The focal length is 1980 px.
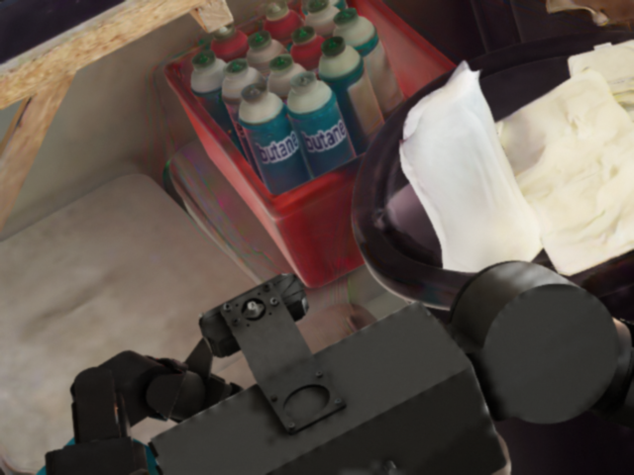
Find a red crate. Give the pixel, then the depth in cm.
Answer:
(300,226), 251.9 cm

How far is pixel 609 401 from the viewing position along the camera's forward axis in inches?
65.89

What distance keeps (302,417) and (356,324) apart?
35.34 inches

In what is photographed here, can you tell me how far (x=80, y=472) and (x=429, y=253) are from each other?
1.589 feet

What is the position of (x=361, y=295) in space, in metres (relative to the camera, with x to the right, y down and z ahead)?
(0.058, 0.076, 2.595)

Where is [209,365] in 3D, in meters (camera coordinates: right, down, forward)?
(-0.125, 0.149, 2.293)

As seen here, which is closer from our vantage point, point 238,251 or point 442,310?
point 442,310

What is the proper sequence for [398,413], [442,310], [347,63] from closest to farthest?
1. [398,413]
2. [442,310]
3. [347,63]

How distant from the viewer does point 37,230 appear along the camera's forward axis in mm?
2898

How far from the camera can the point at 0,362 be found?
268.0 cm

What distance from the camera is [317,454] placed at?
1575 millimetres

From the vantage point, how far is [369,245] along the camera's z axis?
2.282 meters

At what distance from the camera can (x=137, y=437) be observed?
8.061ft

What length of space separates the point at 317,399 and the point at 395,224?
717mm

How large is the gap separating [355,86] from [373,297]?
292 millimetres

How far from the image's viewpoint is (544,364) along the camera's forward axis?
1.640 metres

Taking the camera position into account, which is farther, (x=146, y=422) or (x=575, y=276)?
(x=146, y=422)

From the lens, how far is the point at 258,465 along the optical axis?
1.576 meters
